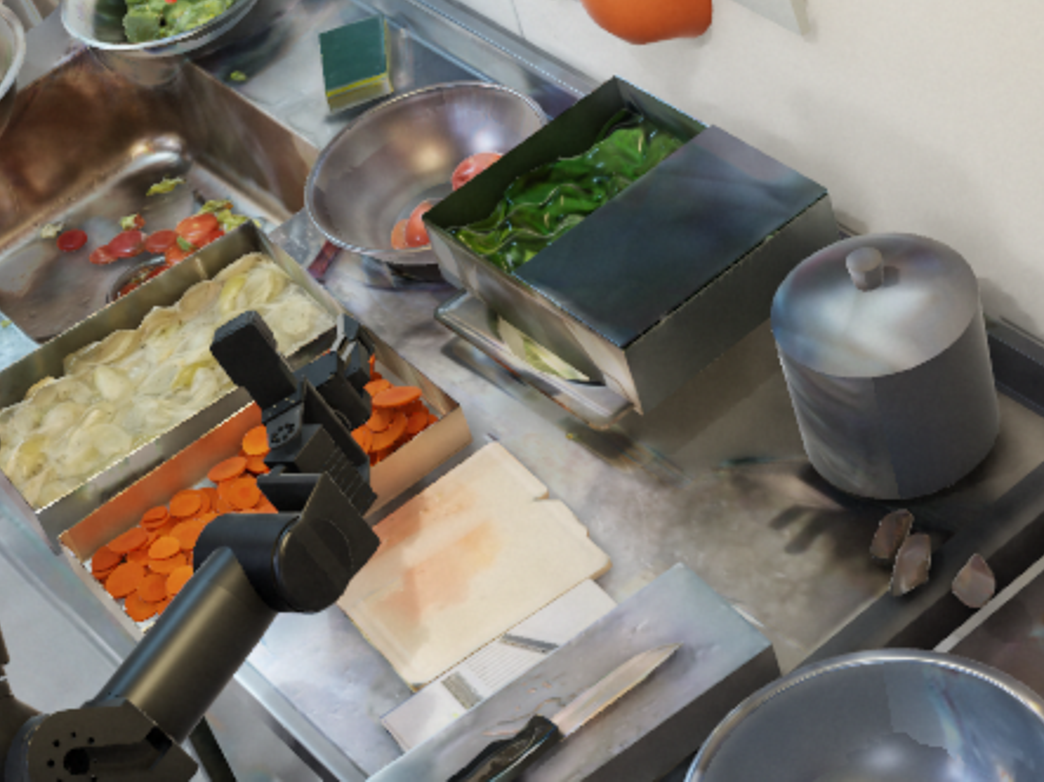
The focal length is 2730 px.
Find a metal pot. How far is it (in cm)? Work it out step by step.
Position in the image: (932, 411)
Edge pixels: (861, 235), (909, 497)
Size in pixels = √((909 - 861)² + (497 - 235)²) = 266 px
Actual size ≈ 22.6 cm
Depth = focal length × actual size / size in pixels = 2730 × 22.6 / 266 = 231.9 cm
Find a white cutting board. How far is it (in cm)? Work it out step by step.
Position in the image: (500, 549)
Edge pixels: (367, 638), (558, 499)
Size in pixels = √((558 - 367)² + (638 - 499)²) = 236 px
Actual size ≈ 21.3 cm
Depth = focal length × actual size / size in pixels = 2730 × 21.3 / 236 = 246.4 cm
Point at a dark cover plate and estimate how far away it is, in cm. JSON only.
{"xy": [738, 201], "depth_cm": 244.8}
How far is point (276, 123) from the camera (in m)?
2.997
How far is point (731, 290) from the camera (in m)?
2.405
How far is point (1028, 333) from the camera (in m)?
2.370
